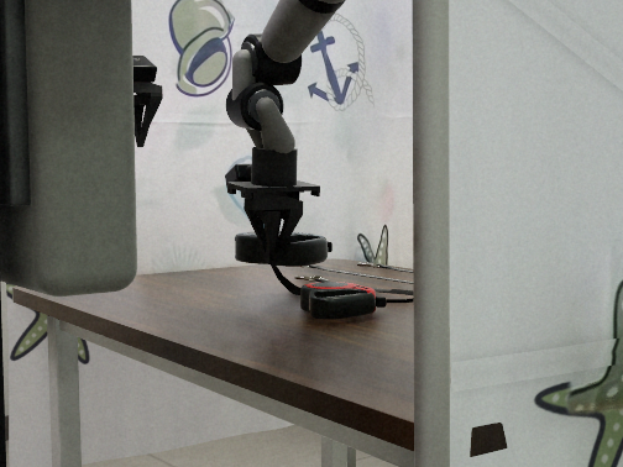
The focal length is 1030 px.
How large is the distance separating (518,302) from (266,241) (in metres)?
0.592

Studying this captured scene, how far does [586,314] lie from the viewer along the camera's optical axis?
30.94 inches

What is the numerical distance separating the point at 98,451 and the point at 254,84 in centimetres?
74.2

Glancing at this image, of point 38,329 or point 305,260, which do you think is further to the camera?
point 38,329

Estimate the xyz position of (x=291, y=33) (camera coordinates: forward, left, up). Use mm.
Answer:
(1167, 23, 227)

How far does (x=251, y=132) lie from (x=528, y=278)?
0.595m

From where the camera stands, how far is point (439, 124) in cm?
55.0

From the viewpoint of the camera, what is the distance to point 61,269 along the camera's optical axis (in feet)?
2.871

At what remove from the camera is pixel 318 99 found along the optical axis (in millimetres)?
1856

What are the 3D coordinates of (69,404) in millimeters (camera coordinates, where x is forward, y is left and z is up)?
(1548, 361, -256)

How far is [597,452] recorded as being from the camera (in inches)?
31.94

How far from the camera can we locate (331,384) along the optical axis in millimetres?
882

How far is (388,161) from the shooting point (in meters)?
1.812

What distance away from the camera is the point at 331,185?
1.891 m

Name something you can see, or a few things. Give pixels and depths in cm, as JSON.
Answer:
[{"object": "red retractable leash", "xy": [350, 304], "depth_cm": 119.3}, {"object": "grey retractable leash", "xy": [309, 244], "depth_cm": 128.8}]

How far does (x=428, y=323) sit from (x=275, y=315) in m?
0.700

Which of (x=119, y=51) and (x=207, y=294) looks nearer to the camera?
(x=119, y=51)

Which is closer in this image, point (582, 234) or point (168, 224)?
point (582, 234)
